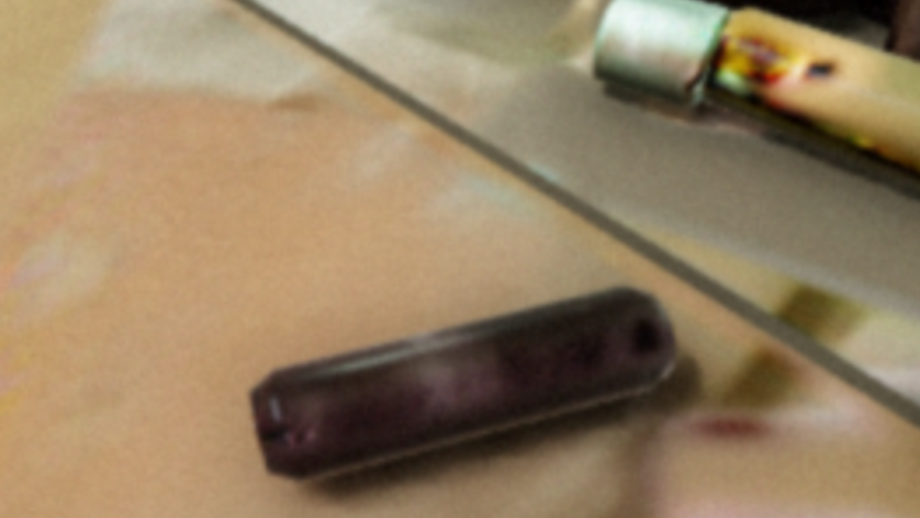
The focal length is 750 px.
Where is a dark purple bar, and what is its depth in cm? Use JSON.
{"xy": [470, 379], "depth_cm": 7.5}
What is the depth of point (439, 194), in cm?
11.1
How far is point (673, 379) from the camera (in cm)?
8.9
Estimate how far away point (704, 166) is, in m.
0.110
